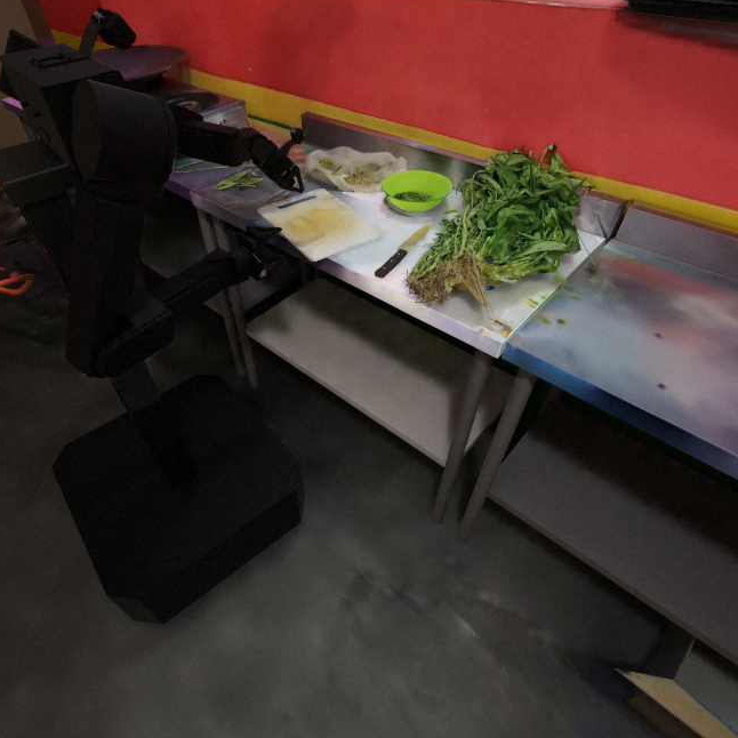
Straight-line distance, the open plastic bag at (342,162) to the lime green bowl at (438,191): 32 centimetres.
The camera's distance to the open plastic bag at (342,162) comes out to 139 centimetres.
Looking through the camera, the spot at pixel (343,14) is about 131 centimetres away.
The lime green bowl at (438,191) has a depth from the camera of 128 centimetres.
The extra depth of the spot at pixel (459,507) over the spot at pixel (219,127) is 52 centimetres.
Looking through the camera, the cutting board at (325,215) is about 122 centimetres away.
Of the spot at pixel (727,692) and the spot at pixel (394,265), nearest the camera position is the spot at pixel (394,265).
